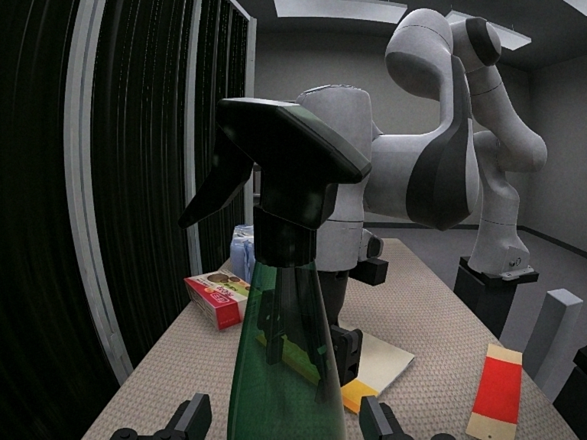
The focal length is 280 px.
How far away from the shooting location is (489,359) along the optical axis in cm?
32.6

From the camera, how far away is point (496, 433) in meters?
0.194

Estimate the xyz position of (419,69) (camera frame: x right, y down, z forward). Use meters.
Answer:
(0.174, -0.208, 0.315)

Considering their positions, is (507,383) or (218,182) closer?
(218,182)

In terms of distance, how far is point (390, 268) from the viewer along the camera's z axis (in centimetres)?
73.2

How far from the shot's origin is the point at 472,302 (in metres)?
0.631

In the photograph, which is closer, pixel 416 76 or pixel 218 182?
pixel 218 182

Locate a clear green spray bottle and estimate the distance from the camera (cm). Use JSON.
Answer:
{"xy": [267, 390], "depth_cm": 11.0}

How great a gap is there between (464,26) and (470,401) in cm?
61.7

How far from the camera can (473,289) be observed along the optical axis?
2.086 feet

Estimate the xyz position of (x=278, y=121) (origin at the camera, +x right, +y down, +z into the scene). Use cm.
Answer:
(-0.5, -3.2, 8.7)

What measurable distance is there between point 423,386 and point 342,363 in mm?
176

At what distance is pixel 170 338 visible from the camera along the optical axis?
0.411 m

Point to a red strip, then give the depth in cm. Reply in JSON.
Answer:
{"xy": [496, 425], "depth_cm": 20.6}

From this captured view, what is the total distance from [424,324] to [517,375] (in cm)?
20.7

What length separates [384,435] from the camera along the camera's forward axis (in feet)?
0.301

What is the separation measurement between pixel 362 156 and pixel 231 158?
5.2 cm

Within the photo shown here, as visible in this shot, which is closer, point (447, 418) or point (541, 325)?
point (447, 418)

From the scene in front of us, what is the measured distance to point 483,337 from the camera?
1.276 feet
